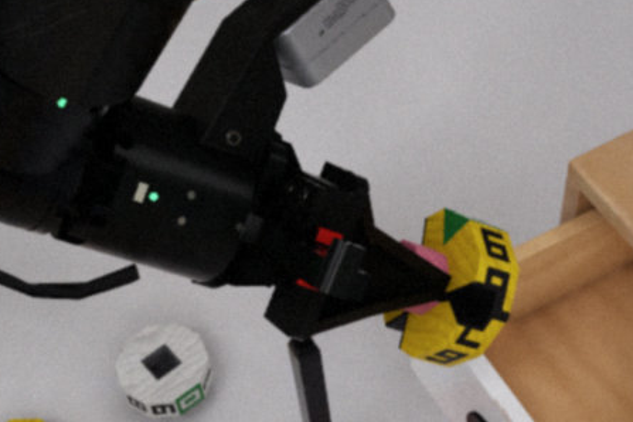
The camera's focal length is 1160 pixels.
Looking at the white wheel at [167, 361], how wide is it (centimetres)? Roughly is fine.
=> around 6 cm
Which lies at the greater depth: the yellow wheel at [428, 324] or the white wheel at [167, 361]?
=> the white wheel
